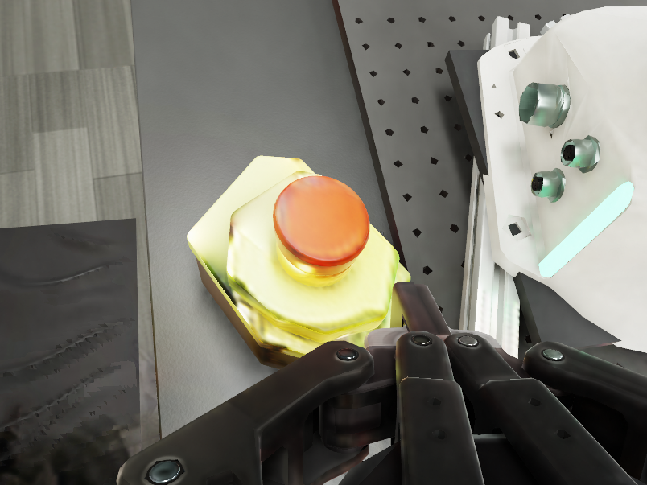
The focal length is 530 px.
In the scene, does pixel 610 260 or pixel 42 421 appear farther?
pixel 42 421

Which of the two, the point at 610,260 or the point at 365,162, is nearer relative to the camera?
the point at 610,260

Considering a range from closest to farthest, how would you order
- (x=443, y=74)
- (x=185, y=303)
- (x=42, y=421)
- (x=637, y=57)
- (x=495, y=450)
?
(x=495, y=450) < (x=637, y=57) < (x=185, y=303) < (x=443, y=74) < (x=42, y=421)

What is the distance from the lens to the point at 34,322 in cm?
112.1

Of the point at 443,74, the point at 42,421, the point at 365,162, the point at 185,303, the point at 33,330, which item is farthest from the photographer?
the point at 33,330

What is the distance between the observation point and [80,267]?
1.198 metres

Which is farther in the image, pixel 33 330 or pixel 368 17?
pixel 33 330

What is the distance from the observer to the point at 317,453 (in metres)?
0.121

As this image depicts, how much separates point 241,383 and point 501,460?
21.7 cm

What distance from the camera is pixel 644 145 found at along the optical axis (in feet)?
0.728

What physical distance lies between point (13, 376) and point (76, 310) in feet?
0.547

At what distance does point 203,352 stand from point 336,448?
18.8cm

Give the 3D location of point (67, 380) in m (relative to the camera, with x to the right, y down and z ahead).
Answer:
(-0.526, 0.283, 1.099)

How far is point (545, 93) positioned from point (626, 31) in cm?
4.6

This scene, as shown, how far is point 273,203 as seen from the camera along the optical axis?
0.250 meters

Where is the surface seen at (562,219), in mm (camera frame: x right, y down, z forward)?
(125, -12, 270)

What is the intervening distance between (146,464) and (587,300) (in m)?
0.250

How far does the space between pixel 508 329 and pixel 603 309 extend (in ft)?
0.162

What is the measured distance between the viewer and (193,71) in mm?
374

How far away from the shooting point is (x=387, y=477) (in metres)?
0.088

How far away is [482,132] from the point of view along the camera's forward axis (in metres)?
0.321

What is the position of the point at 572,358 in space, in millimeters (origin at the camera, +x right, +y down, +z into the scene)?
(57, 26, 119)

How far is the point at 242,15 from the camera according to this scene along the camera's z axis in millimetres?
402
